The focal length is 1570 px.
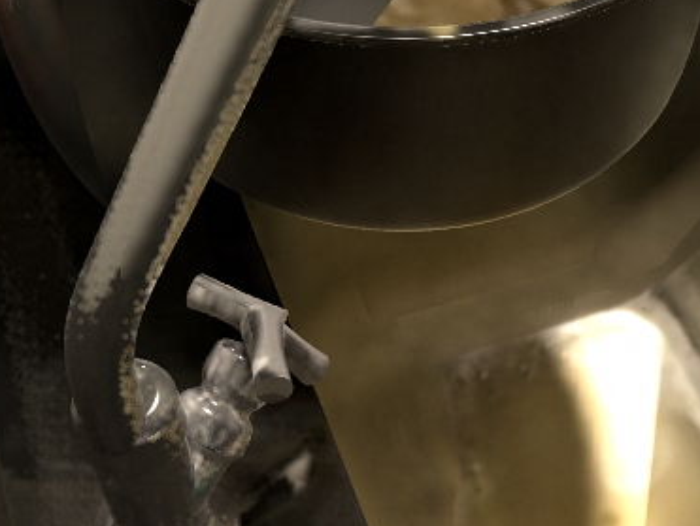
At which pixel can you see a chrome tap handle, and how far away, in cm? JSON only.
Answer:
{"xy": [280, 347], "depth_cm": 40.8}

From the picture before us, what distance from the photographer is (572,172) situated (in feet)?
1.60

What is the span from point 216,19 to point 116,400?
4.31 inches

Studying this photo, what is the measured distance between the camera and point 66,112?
456 mm

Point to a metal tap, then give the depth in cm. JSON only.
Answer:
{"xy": [155, 502], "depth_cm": 40.5}

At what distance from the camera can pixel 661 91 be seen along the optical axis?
19.45 inches

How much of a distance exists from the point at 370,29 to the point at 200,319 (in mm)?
122

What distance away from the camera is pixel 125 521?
1.359ft

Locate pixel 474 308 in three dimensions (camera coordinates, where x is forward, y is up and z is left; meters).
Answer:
(0.710, -0.020, -0.056)

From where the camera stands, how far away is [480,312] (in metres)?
0.71

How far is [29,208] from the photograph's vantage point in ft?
1.70

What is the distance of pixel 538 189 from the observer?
0.49 metres

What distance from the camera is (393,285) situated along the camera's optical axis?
699mm

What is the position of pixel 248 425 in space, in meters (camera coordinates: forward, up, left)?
(0.421, -0.043, 0.027)
